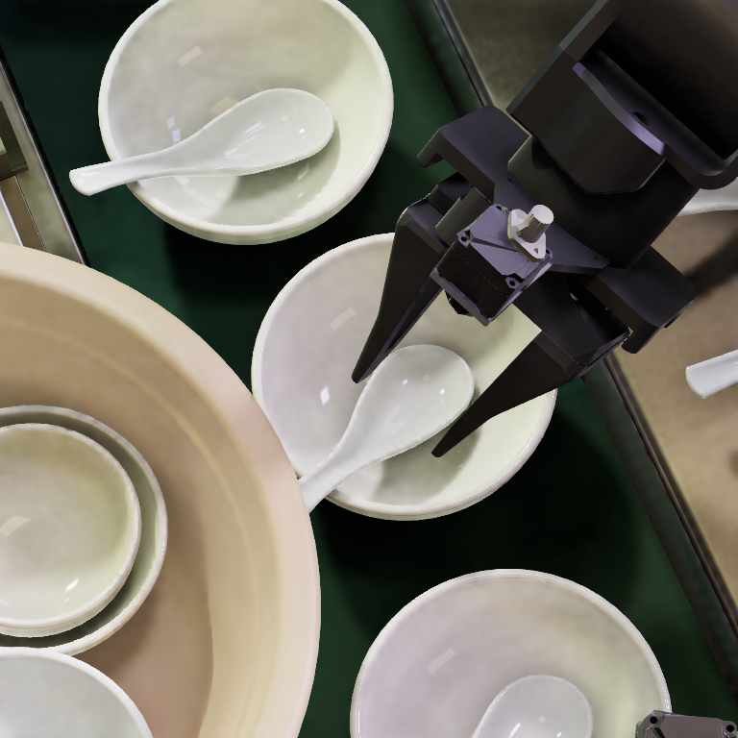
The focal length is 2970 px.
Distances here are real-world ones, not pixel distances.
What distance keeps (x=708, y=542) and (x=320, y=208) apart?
199mm

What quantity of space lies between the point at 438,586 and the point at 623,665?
75mm

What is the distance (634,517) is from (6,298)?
267mm

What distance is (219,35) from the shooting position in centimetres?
121.8

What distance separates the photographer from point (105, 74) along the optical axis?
118.2 cm

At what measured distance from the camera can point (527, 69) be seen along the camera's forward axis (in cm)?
119.4

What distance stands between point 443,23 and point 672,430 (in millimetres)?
200

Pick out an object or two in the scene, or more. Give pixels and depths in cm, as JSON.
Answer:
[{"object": "white spoon", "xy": [391, 396], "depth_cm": 116.5}]

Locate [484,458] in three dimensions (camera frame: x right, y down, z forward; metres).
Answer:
(0.045, 0.035, 1.153)

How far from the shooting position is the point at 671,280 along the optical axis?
1052 mm

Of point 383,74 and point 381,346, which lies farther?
point 383,74

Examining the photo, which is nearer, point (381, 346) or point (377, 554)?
point (381, 346)

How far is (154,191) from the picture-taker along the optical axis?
119.0cm

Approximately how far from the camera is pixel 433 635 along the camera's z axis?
1114 millimetres

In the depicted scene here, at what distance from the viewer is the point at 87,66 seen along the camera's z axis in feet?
4.074

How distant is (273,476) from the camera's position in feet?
3.361

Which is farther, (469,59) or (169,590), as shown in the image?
(469,59)

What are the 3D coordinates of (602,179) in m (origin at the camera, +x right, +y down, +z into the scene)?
(0.078, -0.064, 0.996)
